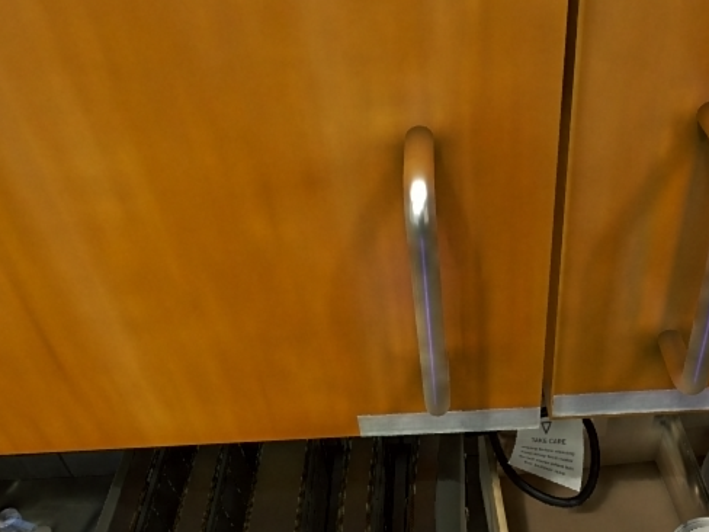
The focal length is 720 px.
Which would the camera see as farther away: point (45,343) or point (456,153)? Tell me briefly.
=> Point (45,343) is further.
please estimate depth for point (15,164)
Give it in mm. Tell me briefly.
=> It's roughly 227mm from the lens.
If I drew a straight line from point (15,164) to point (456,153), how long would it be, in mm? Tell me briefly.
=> About 135mm.
